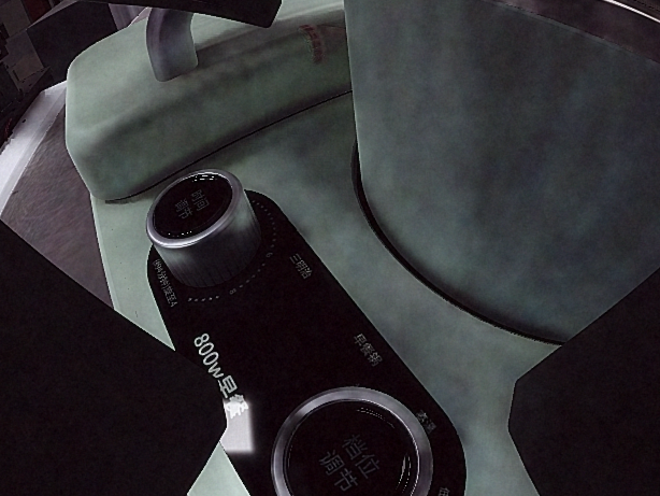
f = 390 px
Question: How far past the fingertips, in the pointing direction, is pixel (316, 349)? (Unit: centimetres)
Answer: Approximately 3.1 centimetres.

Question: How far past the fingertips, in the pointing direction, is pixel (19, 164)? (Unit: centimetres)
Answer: Approximately 21.7 centimetres.

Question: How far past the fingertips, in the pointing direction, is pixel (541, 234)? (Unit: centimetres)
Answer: Approximately 1.1 centimetres.

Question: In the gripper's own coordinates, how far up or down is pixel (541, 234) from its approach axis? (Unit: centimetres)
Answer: Move the gripper 3.2 centimetres up.

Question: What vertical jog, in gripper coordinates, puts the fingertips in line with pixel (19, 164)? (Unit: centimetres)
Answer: Go 9.3 centimetres up.

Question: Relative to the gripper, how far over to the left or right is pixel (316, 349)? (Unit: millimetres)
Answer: Roughly 14 millimetres left for pixel (316, 349).

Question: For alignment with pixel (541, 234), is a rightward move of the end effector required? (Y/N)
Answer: Y

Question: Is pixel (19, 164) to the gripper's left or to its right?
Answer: Left, as far as I can tell.

